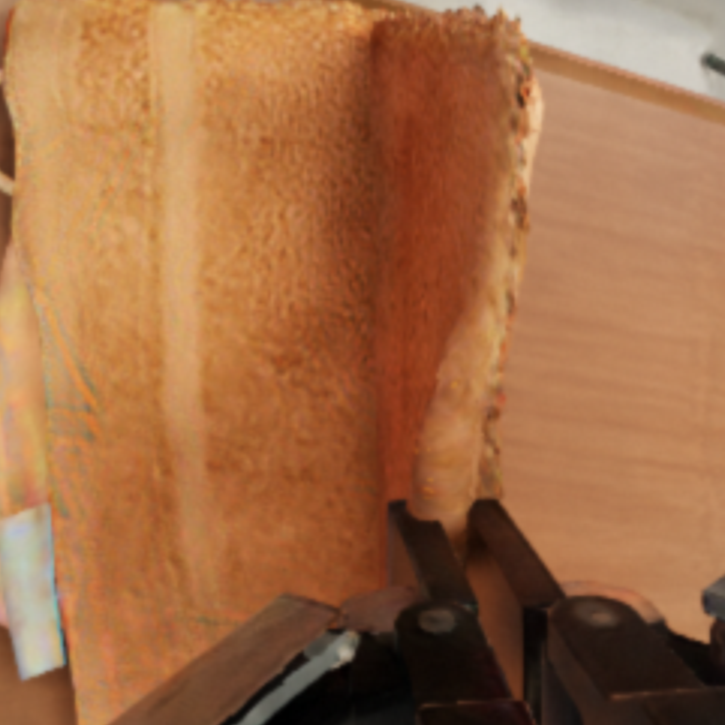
the spot at pixel 702,419 further from lens than the orange folded towel at 248,233
A. Yes
B. No
Answer: A.
the spot at pixel 362,603 further from lens than the spot at pixel 684,215
A. No
B. Yes
Answer: A.
the spot at pixel 585,458 further from lens than the spot at pixel 263,43
A. Yes
B. No
Answer: A.
is the camera less than 4.2 in away from the spot at pixel 172,133
A. Yes
B. No
Answer: B.
I'd like to know the distance between the orange folded towel at 248,233 and the spot at pixel 585,458.
A. 3.2 in
B. 5.0 in
C. 1.3 in
D. 2.0 in
Answer: B.
